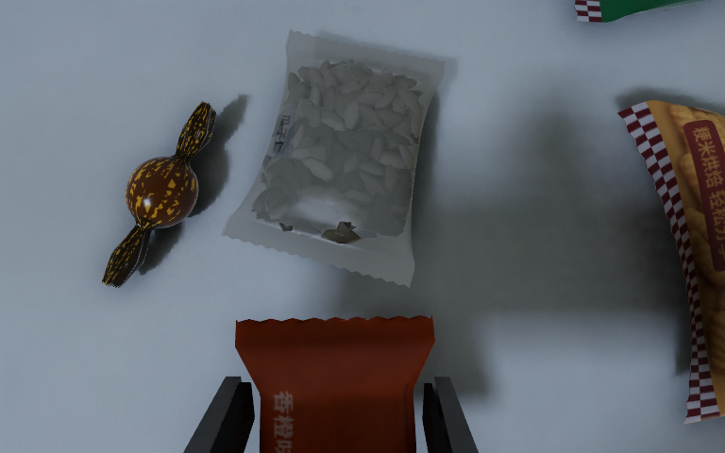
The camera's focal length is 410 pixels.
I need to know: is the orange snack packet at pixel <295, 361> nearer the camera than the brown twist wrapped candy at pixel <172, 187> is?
Yes
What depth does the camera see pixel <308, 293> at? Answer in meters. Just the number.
0.160
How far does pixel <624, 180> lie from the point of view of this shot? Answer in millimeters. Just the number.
169
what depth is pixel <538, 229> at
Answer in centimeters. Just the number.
16.5
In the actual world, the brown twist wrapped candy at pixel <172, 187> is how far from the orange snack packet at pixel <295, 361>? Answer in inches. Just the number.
3.2
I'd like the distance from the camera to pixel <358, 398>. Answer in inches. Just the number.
3.8
